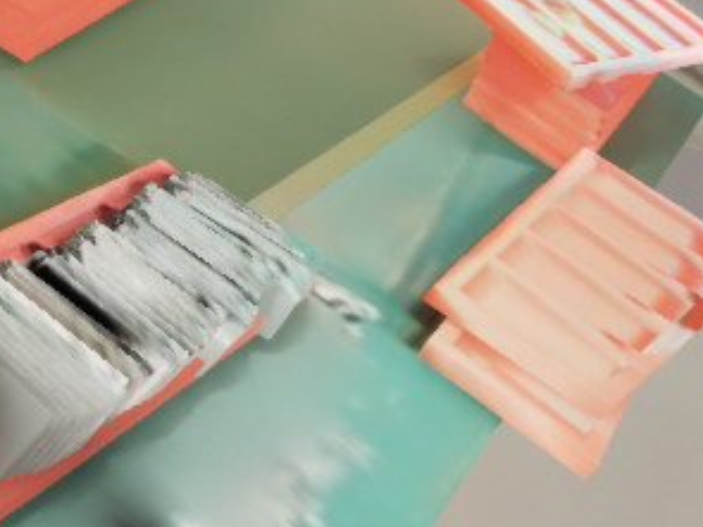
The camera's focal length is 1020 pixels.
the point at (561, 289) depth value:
47.0 inches
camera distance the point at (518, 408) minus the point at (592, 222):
-13.1 inches
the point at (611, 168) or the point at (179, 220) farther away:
the point at (611, 168)
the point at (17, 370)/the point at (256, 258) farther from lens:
the point at (256, 258)
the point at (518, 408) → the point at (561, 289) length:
8.6 inches
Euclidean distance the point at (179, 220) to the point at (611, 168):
29.4 inches
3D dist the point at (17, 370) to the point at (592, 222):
33.4 inches
